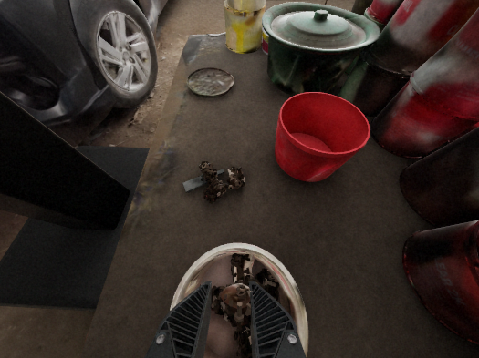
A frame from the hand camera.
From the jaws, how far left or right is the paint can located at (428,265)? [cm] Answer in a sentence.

In the left-right direction, the paint can located at (428,265) is displaced from the claw by 19.6 cm to the right.

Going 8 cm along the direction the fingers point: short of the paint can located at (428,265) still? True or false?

false

